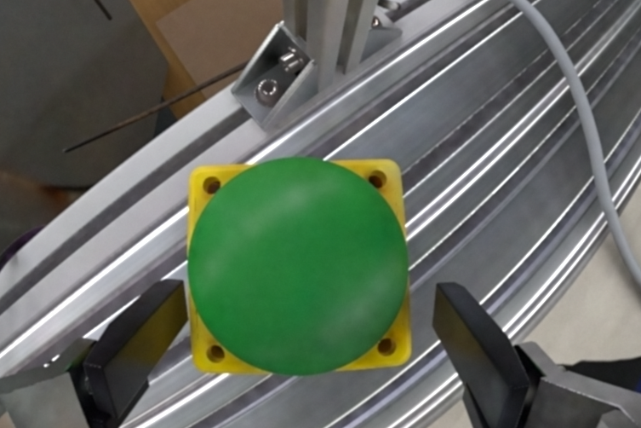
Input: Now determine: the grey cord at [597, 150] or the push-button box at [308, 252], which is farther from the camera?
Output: grey cord
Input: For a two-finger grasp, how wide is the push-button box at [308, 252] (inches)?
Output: 2.3
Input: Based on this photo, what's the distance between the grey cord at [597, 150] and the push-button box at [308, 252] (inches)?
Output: 7.1
